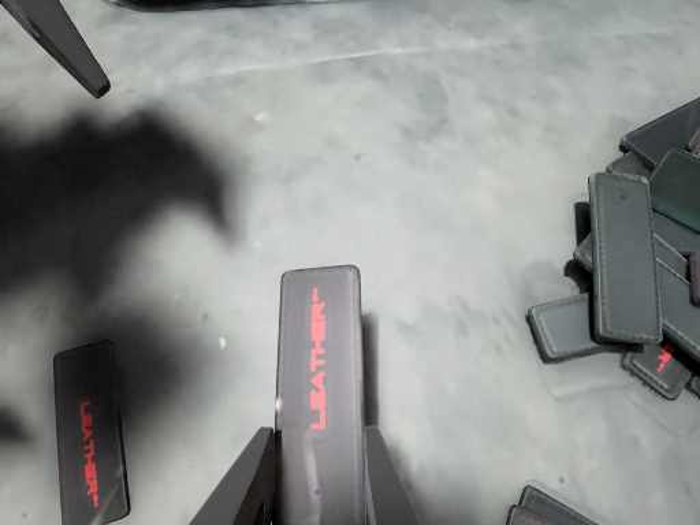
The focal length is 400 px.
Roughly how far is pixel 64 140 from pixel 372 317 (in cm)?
16.9

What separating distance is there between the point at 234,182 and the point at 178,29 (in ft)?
0.332

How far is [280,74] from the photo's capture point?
205mm

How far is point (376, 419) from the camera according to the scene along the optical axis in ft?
0.494

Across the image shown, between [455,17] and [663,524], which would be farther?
[455,17]

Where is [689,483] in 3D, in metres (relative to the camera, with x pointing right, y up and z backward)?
(0.120, -0.078, -0.142)

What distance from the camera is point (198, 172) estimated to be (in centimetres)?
18.6

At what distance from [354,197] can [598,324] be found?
0.350 ft

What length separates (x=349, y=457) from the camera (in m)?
0.098

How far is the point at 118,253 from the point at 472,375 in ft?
0.510

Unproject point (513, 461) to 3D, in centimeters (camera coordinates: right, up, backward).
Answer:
(5.9, -7.2, -14.5)

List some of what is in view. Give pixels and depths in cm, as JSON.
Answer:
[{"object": "leather tag", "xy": [635, 278], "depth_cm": 14.4}]

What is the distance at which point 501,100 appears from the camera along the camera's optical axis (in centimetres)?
19.8

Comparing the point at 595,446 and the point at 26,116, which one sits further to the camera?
the point at 26,116

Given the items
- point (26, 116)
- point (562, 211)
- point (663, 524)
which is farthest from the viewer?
point (26, 116)

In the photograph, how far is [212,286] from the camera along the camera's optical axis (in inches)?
6.63

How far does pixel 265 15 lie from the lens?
0.716ft

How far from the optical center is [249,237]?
17.6cm
